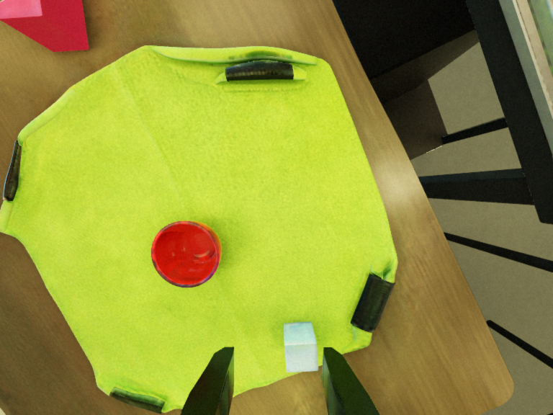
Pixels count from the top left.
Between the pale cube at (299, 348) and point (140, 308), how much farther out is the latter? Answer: 2.4 cm
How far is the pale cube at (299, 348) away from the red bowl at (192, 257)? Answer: 10.8 cm
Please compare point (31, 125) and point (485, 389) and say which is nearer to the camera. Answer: Point (31, 125)
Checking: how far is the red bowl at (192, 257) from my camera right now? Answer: 15.3 cm
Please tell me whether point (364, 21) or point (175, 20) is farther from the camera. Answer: Point (364, 21)
